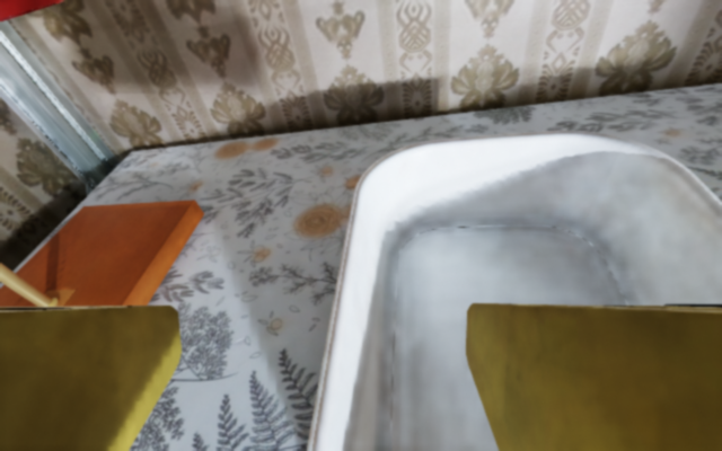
### aim check on point (x=470, y=237), tolerance 2 in
nope

### my fingertips and point (x=178, y=169): how far apart, in inches?
The gap from the gripper tips to point (x=178, y=169) is around 14.4 in.

### Camera-to-point (x=166, y=303) range, in inches?
The distance between the lens and point (x=166, y=303) is 9.4 in.

### In the direction the fingers point, how far is point (x=470, y=237) ahead of the jaws, in inches?
Only counting the approach direction, point (x=470, y=237) is forward of the fingertip plane by 6.0 in.

### Does point (x=166, y=303) lie on the left-hand or right-hand side of the gripper?
Horizontally, point (x=166, y=303) is offset from the gripper to the left.

